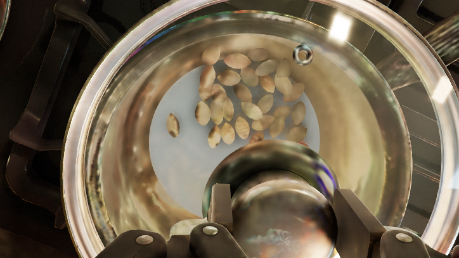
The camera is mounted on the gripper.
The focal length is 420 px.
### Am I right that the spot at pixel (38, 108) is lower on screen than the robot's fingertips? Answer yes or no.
no

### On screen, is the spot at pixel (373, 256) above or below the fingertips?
below

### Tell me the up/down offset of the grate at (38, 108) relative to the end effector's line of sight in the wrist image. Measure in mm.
5 mm up

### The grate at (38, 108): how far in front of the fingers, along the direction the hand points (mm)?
179 mm

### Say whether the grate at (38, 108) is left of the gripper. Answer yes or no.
yes

